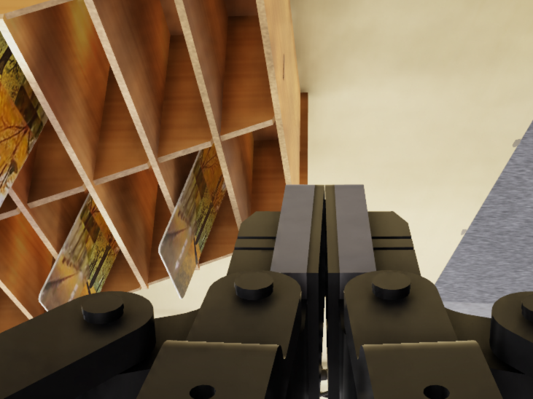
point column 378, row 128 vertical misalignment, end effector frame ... down: 0.087 metres
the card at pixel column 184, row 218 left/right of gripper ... left
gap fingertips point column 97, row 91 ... 0.220 metres
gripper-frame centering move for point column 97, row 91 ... left: 0.090 metres / down: 0.026 metres
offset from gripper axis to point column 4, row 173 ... left: 0.113 metres / down: 0.043 metres
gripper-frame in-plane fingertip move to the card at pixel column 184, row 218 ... left: 0.062 metres / down: 0.086 metres
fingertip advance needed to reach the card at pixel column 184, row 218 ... 0.215 metres
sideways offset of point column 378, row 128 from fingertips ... right: 0.027 metres
